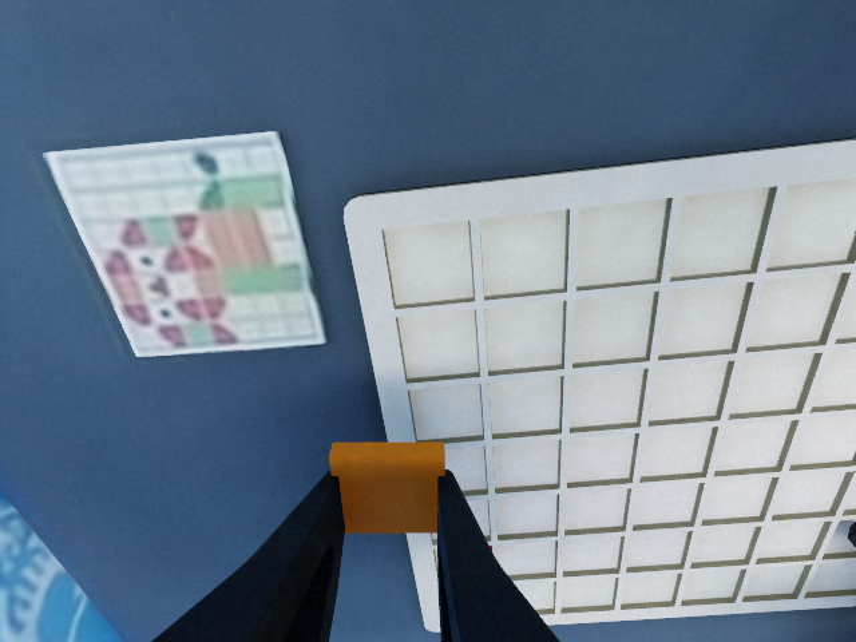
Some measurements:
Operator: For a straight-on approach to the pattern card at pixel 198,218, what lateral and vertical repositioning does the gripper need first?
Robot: left by 6.0 centimeters; up by 5.2 centimeters
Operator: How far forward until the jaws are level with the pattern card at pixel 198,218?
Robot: 5.4 centimeters
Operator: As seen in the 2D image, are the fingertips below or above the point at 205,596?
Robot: above
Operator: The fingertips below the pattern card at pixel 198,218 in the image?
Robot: yes
